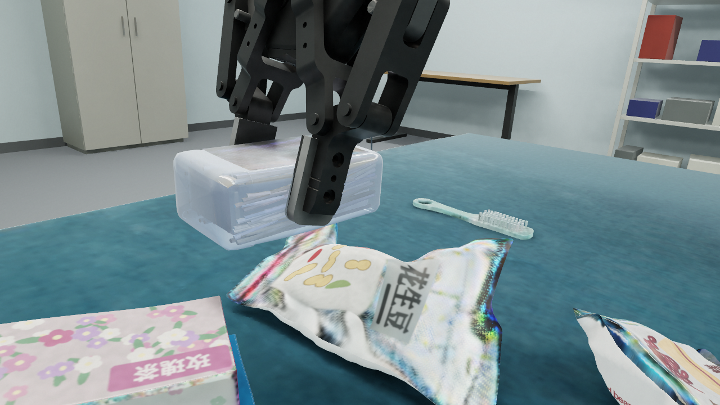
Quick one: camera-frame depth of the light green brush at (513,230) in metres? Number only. 0.531
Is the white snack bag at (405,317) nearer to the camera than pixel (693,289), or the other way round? white snack bag at (405,317)
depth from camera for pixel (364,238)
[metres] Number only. 0.504
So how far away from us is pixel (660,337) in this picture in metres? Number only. 0.281
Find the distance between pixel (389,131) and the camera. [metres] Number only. 0.183
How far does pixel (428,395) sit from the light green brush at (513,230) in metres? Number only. 0.311
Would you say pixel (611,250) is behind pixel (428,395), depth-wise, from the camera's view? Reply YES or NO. YES.
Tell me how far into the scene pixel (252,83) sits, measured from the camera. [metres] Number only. 0.225
